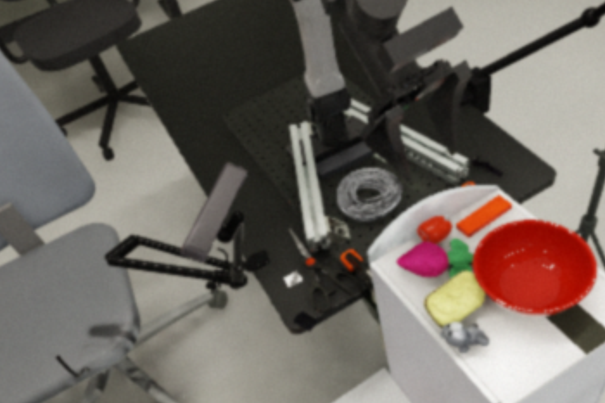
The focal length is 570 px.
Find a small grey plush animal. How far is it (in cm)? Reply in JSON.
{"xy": [467, 339], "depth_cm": 74.1}
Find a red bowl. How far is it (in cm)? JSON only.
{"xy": [538, 284], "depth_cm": 80.0}
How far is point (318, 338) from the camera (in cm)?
178.2
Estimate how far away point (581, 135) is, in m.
2.15
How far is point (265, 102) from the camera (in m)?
1.37
